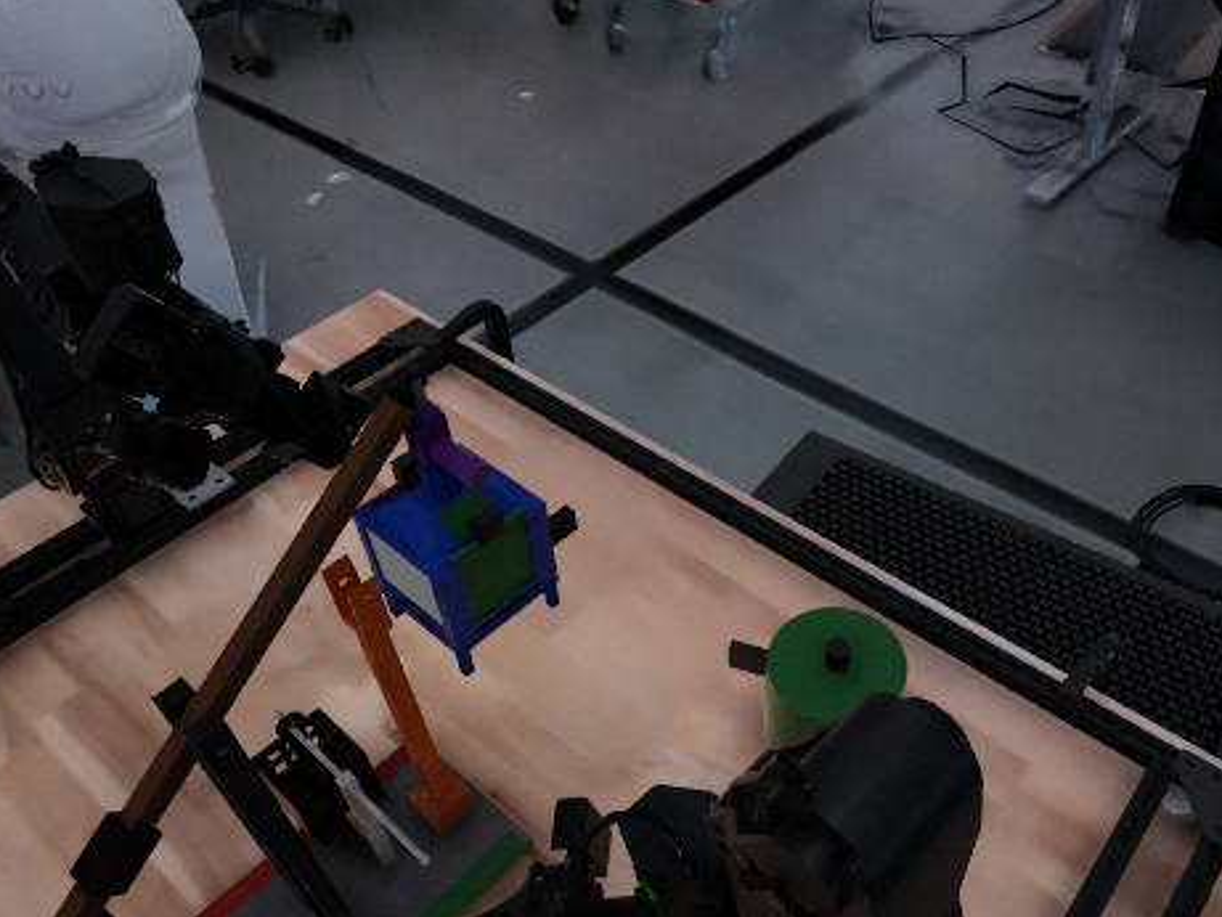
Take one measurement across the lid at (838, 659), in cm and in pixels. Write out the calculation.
Actual size ≈ 10.5 cm
Edges: (771, 685), (895, 637)
Size in the image = √((895 − 771)² + (685 − 637)²) = 133 px
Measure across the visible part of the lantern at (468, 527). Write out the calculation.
Actual size ≈ 10.6 cm
Edges: (402, 604), (511, 479)
Size in the image = √((511 − 402)² + (604 − 479)²) = 166 px
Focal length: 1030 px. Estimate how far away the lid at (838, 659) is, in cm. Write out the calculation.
Distance = focal length × actual size ÷ size in the image = 1030 × 10.5 ÷ 133 = 81.3 cm
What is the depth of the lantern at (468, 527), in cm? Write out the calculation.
Distance = focal length × actual size ÷ size in the image = 1030 × 10.6 ÷ 166 = 65.8 cm
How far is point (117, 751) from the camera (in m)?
0.844
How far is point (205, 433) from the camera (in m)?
0.637
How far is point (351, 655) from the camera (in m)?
0.909
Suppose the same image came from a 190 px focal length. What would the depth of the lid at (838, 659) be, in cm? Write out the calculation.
Distance = focal length × actual size ÷ size in the image = 190 × 10.5 ÷ 133 = 15.0 cm
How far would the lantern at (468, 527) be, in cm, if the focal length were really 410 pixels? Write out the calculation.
Distance = focal length × actual size ÷ size in the image = 410 × 10.6 ÷ 166 = 26.2 cm
